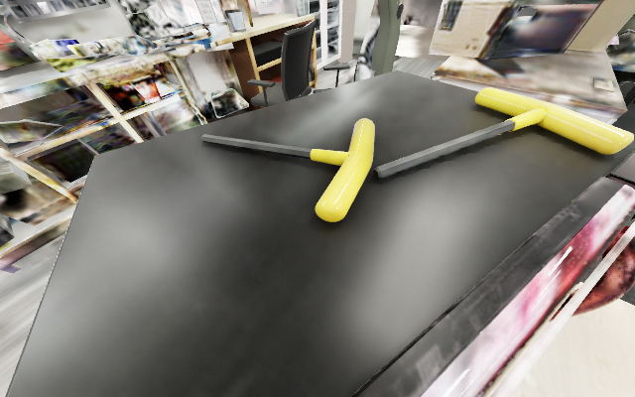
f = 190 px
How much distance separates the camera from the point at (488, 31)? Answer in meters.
About 1.143 m

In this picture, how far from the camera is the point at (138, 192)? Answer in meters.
About 0.167 m

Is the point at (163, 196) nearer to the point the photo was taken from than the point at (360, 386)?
No

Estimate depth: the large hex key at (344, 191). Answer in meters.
About 0.129 m

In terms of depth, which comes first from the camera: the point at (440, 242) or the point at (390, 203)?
The point at (440, 242)

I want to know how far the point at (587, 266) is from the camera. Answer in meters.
About 0.109 m

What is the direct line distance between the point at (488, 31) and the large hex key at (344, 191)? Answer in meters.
About 1.756 m

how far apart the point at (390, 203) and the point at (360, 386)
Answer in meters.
About 0.105 m

